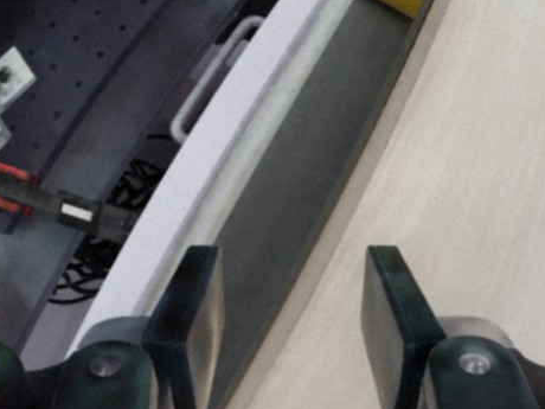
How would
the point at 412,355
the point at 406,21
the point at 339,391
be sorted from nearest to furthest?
1. the point at 412,355
2. the point at 339,391
3. the point at 406,21

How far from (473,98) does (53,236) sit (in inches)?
10.19

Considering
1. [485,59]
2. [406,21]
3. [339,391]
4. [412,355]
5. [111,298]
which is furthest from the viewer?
[406,21]

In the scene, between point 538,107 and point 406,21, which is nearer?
point 538,107

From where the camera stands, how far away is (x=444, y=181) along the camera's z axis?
0.484ft

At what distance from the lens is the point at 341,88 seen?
31.3 cm

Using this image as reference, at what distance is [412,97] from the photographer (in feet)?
0.49

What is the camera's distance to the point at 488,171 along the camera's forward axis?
0.15 metres

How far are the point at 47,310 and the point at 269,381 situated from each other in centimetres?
98.0

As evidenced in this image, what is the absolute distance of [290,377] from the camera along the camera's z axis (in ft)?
0.44

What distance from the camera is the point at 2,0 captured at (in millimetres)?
255

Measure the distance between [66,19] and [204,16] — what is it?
0.10m

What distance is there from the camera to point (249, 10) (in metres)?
0.35

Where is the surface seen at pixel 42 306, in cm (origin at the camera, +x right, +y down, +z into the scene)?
(-16.0, 7.4, 25.7)

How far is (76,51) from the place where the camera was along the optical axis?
0.26 m

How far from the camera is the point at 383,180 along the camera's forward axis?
0.14m

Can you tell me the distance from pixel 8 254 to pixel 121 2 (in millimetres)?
195

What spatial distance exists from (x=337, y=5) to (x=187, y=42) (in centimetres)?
11.1

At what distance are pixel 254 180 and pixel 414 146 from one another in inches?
6.45

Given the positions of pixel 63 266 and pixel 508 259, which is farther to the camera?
pixel 63 266

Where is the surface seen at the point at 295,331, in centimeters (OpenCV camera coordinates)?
(0.7, 4.3, 13.6)

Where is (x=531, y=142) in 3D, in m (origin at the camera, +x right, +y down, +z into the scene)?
(0.111, -0.024, 0.154)

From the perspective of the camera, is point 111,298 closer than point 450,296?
No
